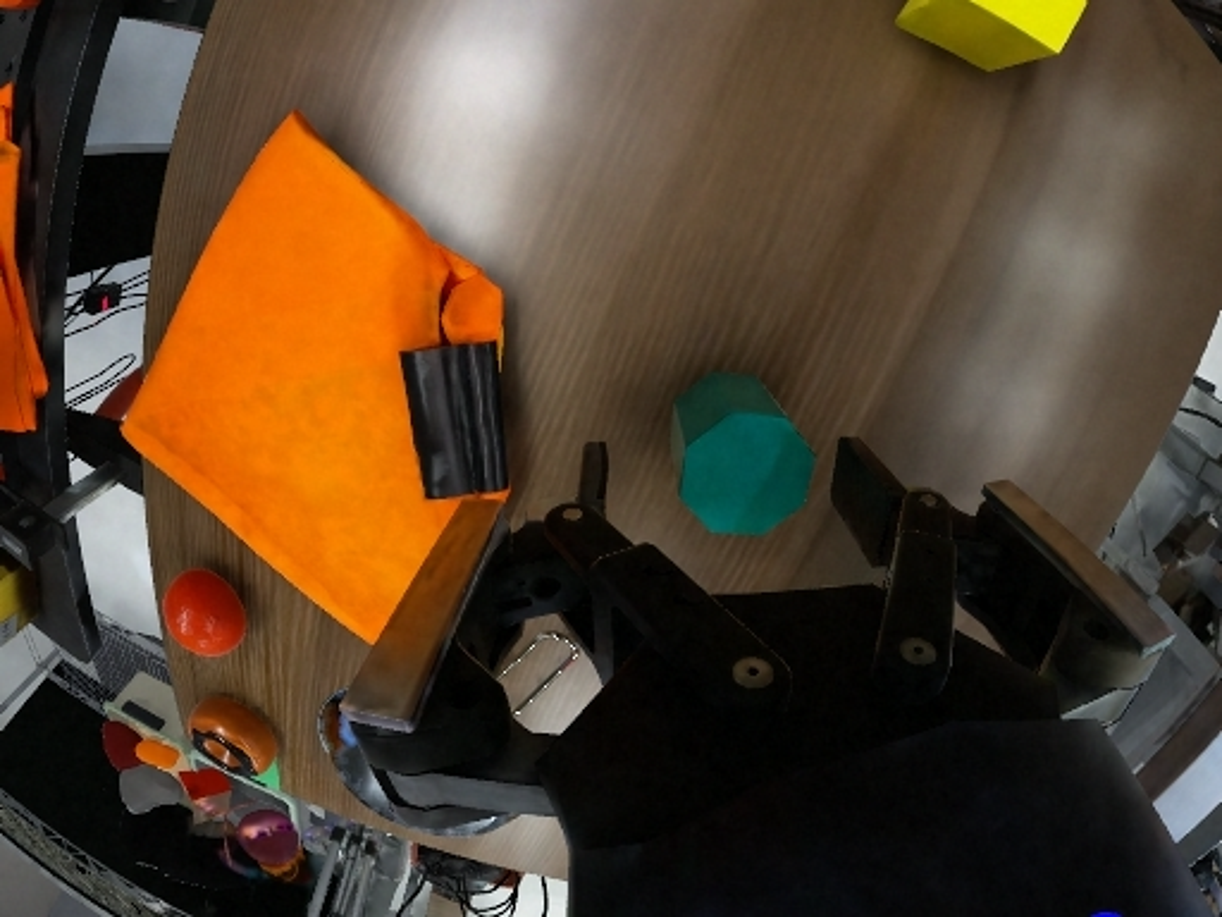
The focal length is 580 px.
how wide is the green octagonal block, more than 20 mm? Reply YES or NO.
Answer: YES
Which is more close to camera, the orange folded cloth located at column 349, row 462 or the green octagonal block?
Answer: the green octagonal block
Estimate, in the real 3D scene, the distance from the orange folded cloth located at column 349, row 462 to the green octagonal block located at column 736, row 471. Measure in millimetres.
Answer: 125 mm
